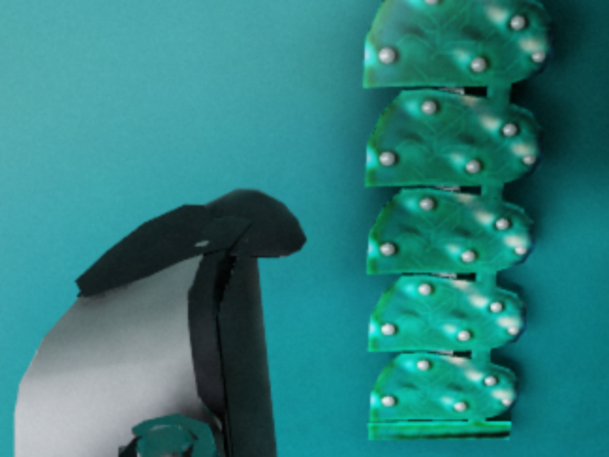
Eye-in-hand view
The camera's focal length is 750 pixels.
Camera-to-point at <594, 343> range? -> Looks like 6.6 inches.
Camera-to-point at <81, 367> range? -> Looks like 3.0 inches.
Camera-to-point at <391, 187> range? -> Looks like 6.0 inches.
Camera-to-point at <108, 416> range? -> Looks like 3.0 inches.
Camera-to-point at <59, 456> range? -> Looks like 3.0 inches.
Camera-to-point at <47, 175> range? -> Looks like 6.2 inches.
